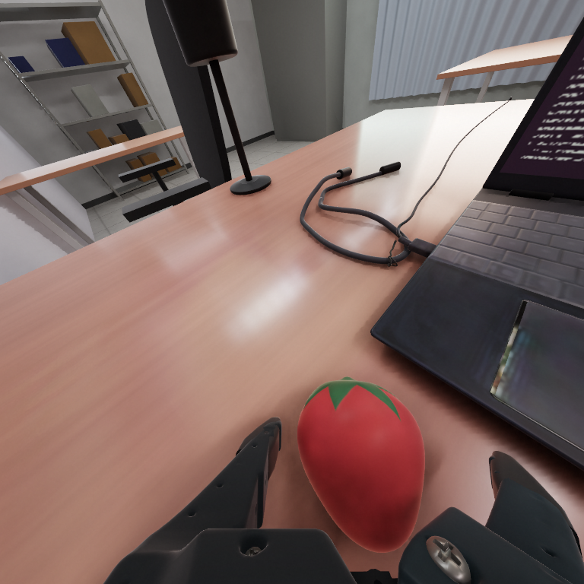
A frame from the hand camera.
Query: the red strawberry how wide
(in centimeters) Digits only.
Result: 4.5
